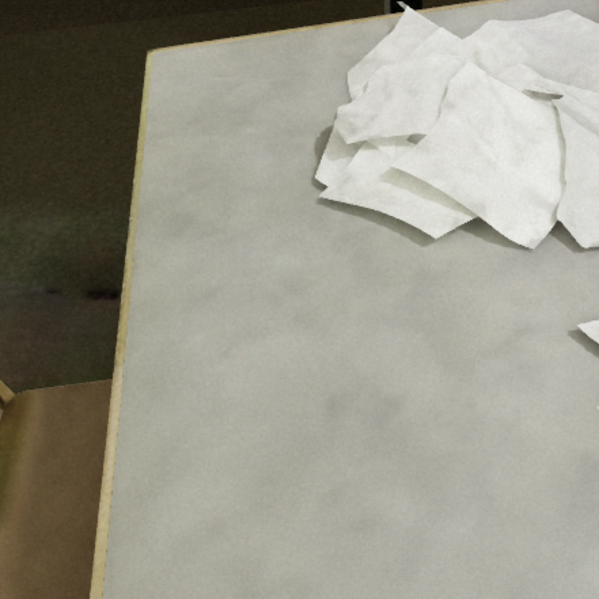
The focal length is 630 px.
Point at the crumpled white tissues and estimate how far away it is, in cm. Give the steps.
Pixel: (485, 144)
Opposite edges: (440, 116), (563, 193)
Apparent size = √((563 − 440)² + (193 − 116)²) = 145 px
Physical size ≈ 11.2 cm
Distance from the camera = focal length × physical size ÷ apparent size = 630 × 11.2 ÷ 145 = 48.7 cm
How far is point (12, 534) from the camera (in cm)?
66.5
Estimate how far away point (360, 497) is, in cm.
35.4
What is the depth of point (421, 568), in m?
0.329
